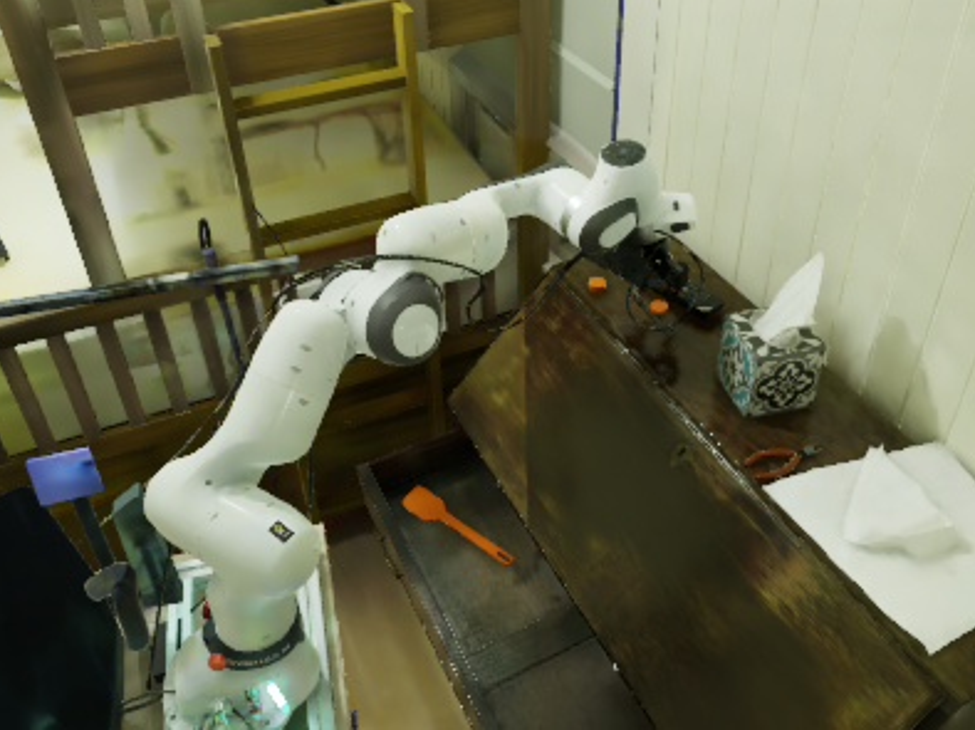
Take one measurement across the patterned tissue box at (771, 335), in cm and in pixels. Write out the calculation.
Real size ≈ 14.1 cm
Edge pixels: (722, 337), (816, 334)
Size in the image = √((816 − 722)² + (337 − 334)²) = 94 px
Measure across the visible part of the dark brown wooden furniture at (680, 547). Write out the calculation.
Real size ≈ 33.7 cm
Edge pixels: (593, 628), (749, 484)
Size in the image = √((749 − 593)² + (628 − 484)²) = 212 px
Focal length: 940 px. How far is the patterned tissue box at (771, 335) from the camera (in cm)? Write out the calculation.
Distance = focal length × real size ÷ size in the image = 940 × 14.1 ÷ 94 = 141.0 cm
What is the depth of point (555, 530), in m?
1.59
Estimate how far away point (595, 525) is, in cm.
153.8
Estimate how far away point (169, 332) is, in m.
2.18
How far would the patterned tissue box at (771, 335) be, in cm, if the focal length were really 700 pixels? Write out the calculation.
Distance = focal length × real size ÷ size in the image = 700 × 14.1 ÷ 94 = 105.0 cm
